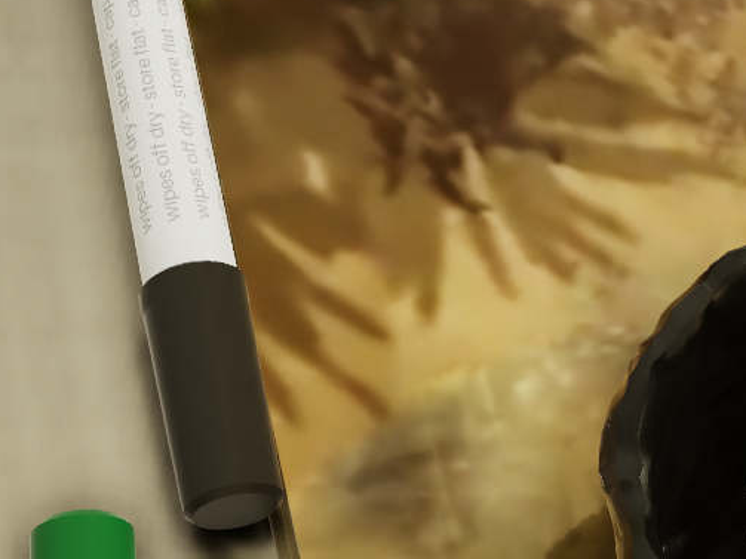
How far back from the lens is the cylinder at [195, 352]?
32.5 cm
Could you estimate how far the marker at [140, 101] is from the camera?
34.9 cm
need width of the cylinder at [195, 352]
1.6 cm
